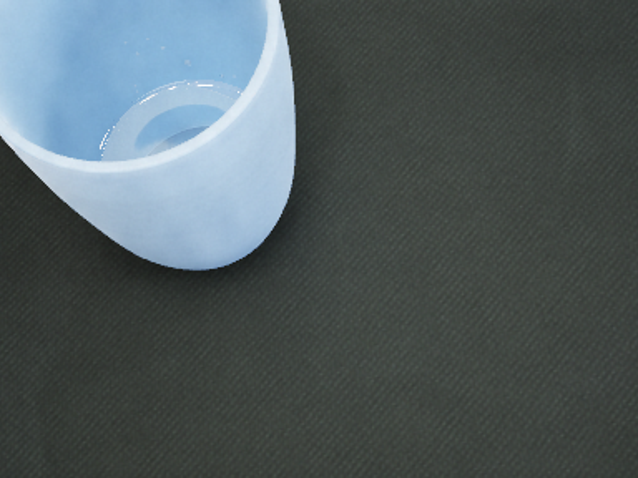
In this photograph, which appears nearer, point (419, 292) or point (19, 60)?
point (19, 60)

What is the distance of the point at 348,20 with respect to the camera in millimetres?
426

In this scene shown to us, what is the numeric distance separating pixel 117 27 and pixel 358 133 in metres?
0.086

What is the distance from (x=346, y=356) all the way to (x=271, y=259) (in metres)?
0.039

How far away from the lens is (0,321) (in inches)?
15.82

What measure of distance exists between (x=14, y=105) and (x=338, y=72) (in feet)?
0.397

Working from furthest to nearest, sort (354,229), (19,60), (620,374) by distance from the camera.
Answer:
(354,229), (620,374), (19,60)

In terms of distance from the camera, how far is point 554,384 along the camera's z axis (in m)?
0.374

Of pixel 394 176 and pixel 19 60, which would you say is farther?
pixel 394 176

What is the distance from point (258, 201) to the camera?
0.349 m

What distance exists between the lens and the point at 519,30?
1.370ft

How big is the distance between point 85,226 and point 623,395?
6.84 inches

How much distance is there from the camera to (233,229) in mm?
354

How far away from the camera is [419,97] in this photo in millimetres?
413

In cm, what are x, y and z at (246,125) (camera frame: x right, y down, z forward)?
(-1.7, -2.7, 30.6)

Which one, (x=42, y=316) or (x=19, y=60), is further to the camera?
(x=42, y=316)

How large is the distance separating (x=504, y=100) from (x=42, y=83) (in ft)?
0.476

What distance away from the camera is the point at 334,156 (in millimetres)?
409

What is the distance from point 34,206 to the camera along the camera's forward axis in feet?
1.361

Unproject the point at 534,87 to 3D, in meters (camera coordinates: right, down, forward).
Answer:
(0.068, -0.048, 0.410)

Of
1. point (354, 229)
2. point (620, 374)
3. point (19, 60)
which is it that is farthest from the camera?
point (354, 229)

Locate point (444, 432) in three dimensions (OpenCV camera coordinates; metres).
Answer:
(0.036, 0.056, 0.373)

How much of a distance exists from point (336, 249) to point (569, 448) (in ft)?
0.302
